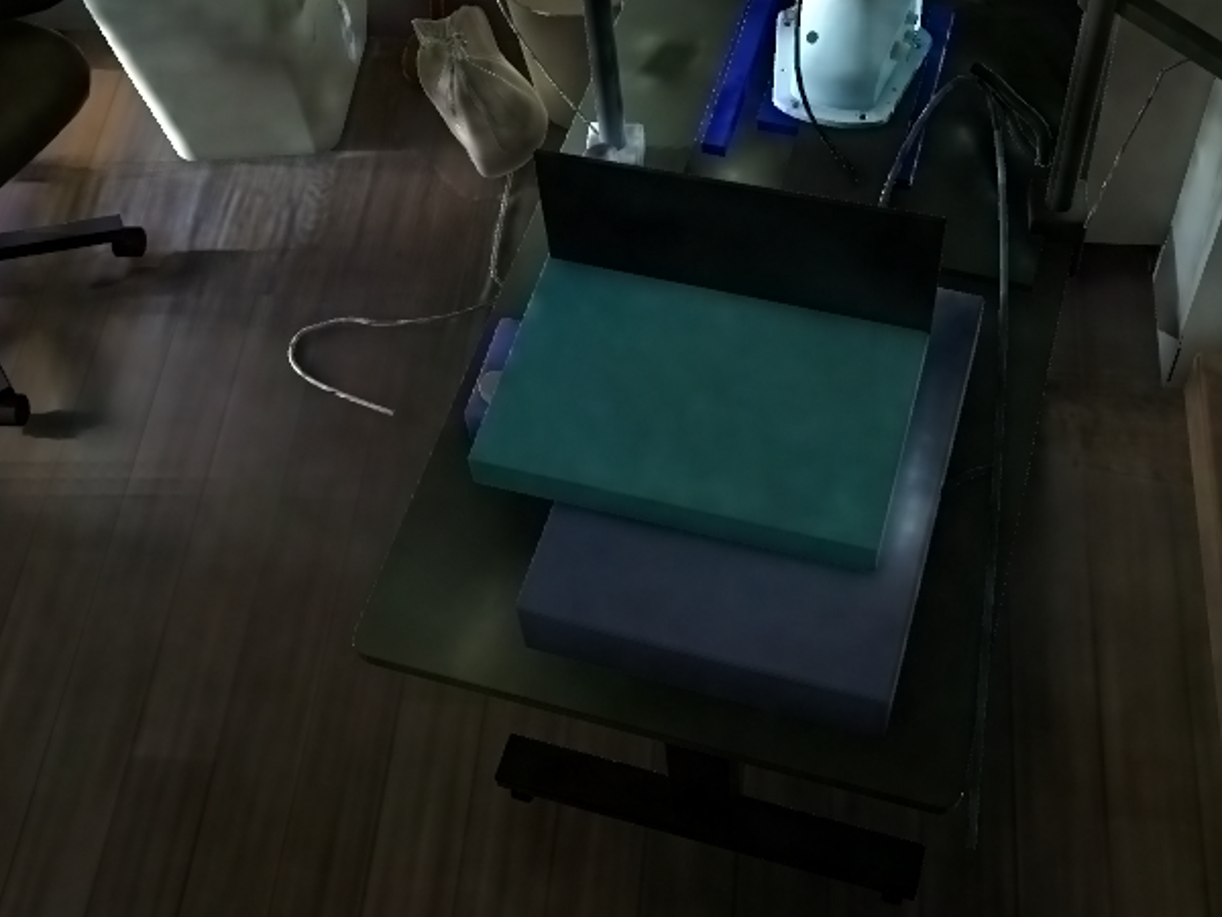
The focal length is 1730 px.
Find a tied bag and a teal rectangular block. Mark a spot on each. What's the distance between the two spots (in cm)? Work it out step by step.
Tied bag: pixel (465, 100), depth: about 292.4 cm
Teal rectangular block: pixel (648, 314), depth: about 175.6 cm
Offset across the image: about 49.2 cm
Depth offset = 292.4 - 175.6 = 116.8 cm
Distance = sqrt(offset across the image^2 + depth offset^2) = sqrt(49.2^2 + 116.8^2) = 126.7 cm
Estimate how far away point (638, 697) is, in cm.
166.4
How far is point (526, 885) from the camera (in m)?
2.344
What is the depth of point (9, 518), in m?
2.718
